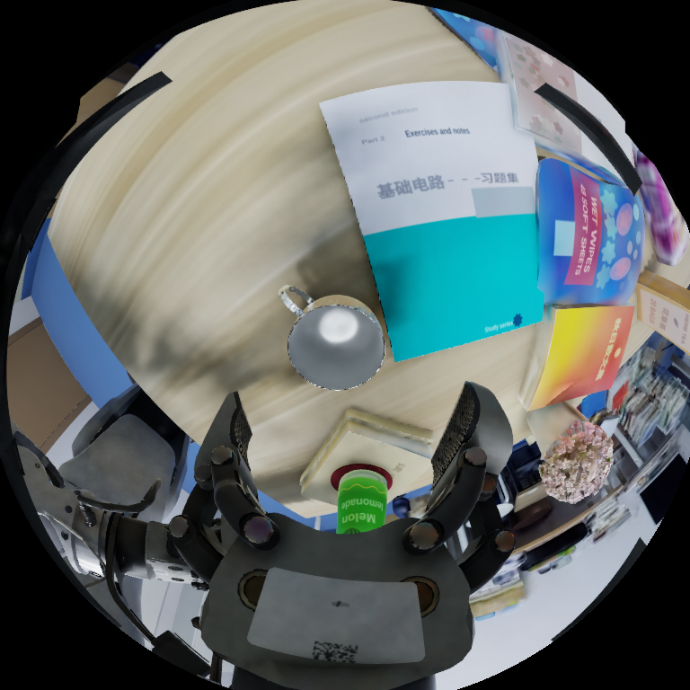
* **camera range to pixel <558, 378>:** 24.5 cm.
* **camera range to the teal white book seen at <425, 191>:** 17.5 cm.
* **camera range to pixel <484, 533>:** 6.1 cm.
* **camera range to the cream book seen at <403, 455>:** 29.1 cm.
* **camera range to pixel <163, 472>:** 32.8 cm.
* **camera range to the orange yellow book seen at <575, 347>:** 22.5 cm.
